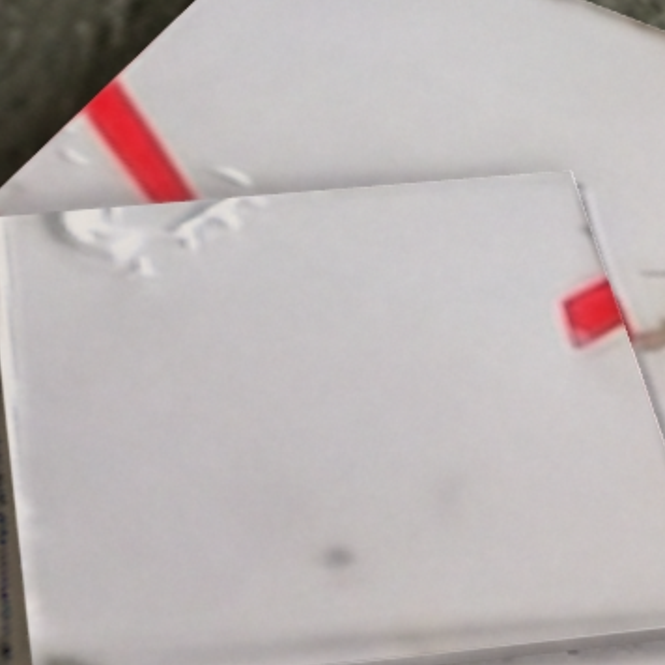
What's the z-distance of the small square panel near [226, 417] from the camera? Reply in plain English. The small square panel near [226, 417] is at a depth of 34.7cm.
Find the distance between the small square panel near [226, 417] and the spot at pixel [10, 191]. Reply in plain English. The 3D distance between the small square panel near [226, 417] and the spot at pixel [10, 191] comes to 6.1cm.
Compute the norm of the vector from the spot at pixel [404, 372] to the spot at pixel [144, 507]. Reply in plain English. The spot at pixel [144, 507] lies at a distance from the spot at pixel [404, 372] of about 4.5cm.
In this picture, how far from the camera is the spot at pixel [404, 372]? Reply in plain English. The camera is separated from the spot at pixel [404, 372] by 35.5cm.
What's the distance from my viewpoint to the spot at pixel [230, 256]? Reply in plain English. In this image, the depth of the spot at pixel [230, 256] is roughly 37.0cm.
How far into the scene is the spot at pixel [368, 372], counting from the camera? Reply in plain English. The photo places the spot at pixel [368, 372] at a depth of 35.4cm.
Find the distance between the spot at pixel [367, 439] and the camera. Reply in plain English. From where the picture was taken, the spot at pixel [367, 439] is about 34.5cm away.
